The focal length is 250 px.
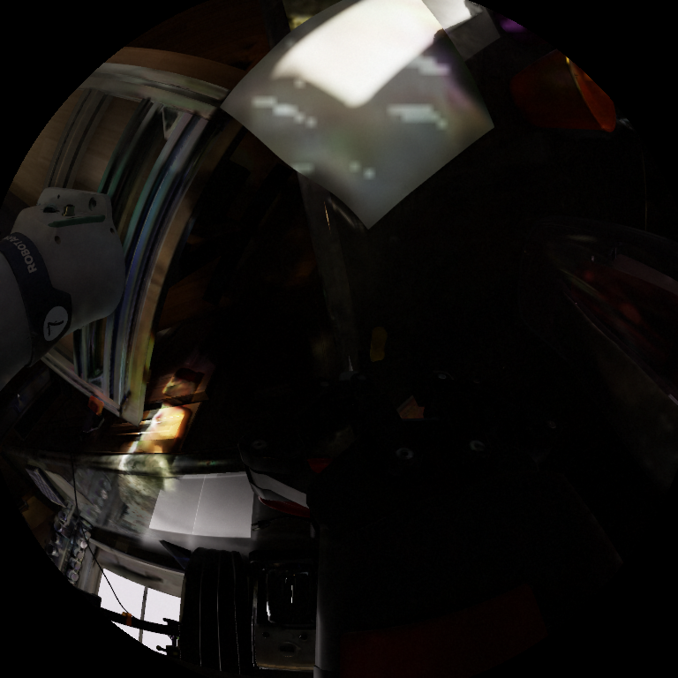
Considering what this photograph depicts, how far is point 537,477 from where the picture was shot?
33 millimetres

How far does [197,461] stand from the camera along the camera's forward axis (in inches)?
10.85

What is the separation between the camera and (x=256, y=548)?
1.476ft

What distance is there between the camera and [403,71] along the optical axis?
0.338ft

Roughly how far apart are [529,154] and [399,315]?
0.684ft

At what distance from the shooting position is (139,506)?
33.0 cm

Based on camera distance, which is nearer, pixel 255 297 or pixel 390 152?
pixel 390 152

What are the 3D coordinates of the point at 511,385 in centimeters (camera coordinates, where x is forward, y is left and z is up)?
(26.6, -22.3, -6.0)

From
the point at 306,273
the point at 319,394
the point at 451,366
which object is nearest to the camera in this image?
the point at 319,394

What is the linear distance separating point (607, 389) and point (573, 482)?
86.7cm

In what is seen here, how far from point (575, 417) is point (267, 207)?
113.8 cm

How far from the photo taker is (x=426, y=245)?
175 mm

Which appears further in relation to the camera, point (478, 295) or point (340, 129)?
point (478, 295)

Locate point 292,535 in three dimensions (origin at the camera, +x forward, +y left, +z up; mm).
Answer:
(404, 97, -411)

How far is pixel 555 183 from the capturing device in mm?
151

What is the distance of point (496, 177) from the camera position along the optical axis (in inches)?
5.93

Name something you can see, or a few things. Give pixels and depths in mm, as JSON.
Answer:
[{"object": "small yellow cylinder", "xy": [380, 335], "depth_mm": 197}]
